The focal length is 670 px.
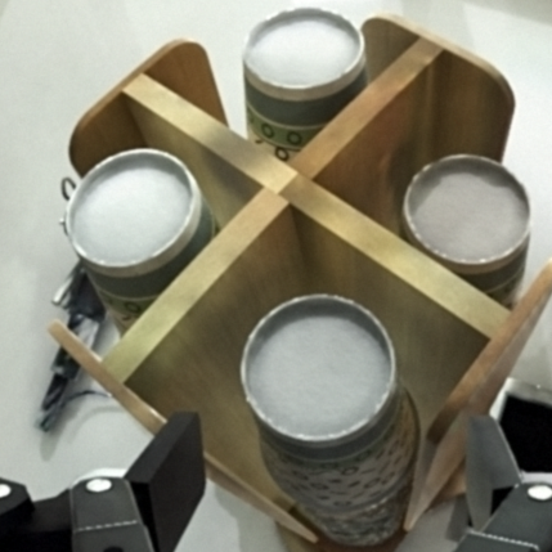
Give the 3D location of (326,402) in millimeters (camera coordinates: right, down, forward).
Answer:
(19, 48, 251)

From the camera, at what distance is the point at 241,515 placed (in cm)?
66.6

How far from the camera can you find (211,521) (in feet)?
2.191

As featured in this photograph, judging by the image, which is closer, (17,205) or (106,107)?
(106,107)

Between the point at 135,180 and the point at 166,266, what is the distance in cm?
4.5

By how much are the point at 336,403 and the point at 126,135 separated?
0.182 metres

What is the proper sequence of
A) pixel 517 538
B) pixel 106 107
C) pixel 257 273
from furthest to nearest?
pixel 106 107 > pixel 257 273 > pixel 517 538

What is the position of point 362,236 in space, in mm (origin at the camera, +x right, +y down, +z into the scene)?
(34, -16, 261)

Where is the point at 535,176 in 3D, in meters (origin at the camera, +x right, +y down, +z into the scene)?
(0.326, -0.128, 0.793)

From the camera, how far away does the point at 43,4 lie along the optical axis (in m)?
1.099

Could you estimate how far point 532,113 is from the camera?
838 millimetres

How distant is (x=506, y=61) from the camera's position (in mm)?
886

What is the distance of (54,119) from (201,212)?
766 mm

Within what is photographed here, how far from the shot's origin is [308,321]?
10.53 inches

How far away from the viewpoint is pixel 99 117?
12.48 inches

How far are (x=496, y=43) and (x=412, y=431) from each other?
29.89 inches

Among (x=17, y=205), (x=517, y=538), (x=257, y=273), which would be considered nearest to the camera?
(x=517, y=538)

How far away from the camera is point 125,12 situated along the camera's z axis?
1.047 metres

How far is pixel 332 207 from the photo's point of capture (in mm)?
269

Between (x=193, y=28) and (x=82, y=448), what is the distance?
25.43 inches

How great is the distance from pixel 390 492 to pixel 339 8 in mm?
834

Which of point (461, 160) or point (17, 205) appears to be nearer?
point (461, 160)
